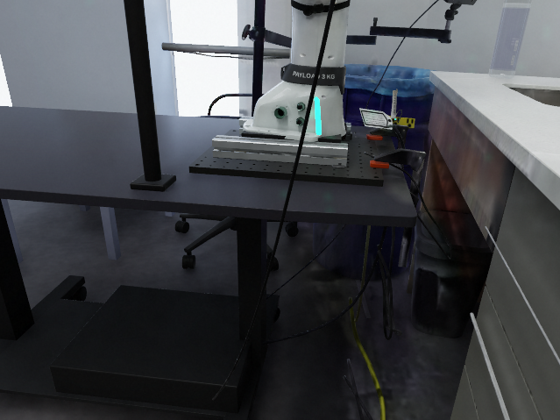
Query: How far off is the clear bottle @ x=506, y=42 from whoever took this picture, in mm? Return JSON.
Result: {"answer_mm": 1163}
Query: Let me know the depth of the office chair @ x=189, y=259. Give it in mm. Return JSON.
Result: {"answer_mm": 1807}
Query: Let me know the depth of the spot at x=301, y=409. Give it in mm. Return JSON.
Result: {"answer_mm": 1174}
